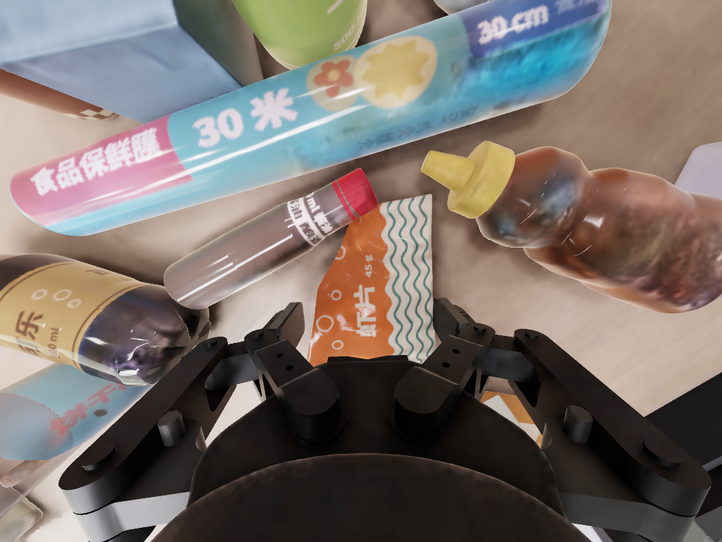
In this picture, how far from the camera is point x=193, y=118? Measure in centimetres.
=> The camera is 10.4 centimeters from point x=193, y=118.
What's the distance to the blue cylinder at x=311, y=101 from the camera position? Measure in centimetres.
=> Approximately 9.8 centimeters.
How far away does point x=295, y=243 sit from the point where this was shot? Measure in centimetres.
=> Close to 13.0 centimeters.
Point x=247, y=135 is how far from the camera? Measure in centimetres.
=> That's 10.3 centimeters.
